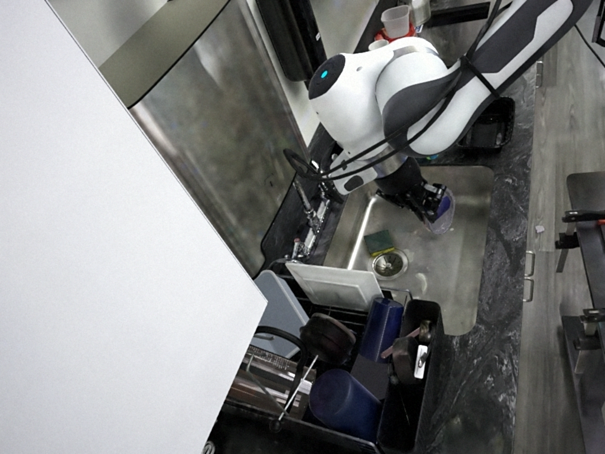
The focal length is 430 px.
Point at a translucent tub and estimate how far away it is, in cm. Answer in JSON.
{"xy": [392, 18], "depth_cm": 173.3}
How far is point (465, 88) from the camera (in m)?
0.479
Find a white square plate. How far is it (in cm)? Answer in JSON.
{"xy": [332, 284], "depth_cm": 84.0}
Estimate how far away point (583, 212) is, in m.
0.996
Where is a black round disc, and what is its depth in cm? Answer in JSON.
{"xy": [331, 335], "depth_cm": 76.2}
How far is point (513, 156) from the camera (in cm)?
118.2
